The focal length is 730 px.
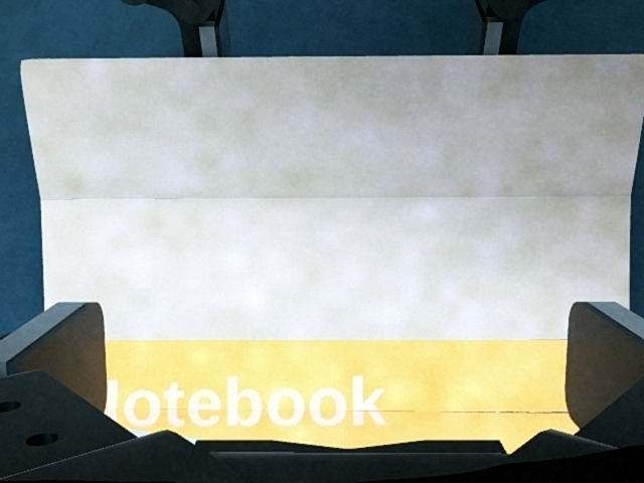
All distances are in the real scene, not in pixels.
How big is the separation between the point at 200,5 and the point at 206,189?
2.49 inches

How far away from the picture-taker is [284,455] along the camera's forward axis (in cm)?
6.9

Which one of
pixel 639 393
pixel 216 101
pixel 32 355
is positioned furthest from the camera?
pixel 216 101

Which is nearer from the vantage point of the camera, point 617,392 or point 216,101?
point 617,392

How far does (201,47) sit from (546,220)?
0.440 ft

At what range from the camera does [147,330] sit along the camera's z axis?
0.862ft

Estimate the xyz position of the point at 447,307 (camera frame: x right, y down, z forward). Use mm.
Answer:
(45, 24, 260)

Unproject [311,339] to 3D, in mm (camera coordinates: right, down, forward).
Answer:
(-4, 35, 261)

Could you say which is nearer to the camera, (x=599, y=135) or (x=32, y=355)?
(x=32, y=355)

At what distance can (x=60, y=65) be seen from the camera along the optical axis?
0.242 m

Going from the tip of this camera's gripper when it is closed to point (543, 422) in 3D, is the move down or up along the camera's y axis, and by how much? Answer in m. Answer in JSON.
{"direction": "down", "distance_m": 0.044}

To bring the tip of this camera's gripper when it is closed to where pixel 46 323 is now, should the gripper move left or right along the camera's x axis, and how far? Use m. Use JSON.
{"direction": "left", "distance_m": 0.046}

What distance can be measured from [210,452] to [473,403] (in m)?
0.202

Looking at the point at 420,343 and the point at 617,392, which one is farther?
the point at 420,343

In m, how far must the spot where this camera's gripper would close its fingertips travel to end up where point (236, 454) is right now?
0.072

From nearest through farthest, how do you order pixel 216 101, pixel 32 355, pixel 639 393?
pixel 639 393, pixel 32 355, pixel 216 101

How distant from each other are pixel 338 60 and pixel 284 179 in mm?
45

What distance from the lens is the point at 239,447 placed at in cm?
7.3

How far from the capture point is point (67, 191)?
0.850 ft

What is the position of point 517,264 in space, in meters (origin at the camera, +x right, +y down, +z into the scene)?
(0.070, 0.008, 0.259)

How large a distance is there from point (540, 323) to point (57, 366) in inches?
7.51

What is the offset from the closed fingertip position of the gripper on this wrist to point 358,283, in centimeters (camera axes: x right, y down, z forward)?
(1.1, -0.5, 12.1)

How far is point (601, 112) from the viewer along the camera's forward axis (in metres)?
0.247

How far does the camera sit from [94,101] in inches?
9.68

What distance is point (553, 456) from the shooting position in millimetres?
49

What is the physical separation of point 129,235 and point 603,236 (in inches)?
6.68

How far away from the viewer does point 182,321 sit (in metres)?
0.262
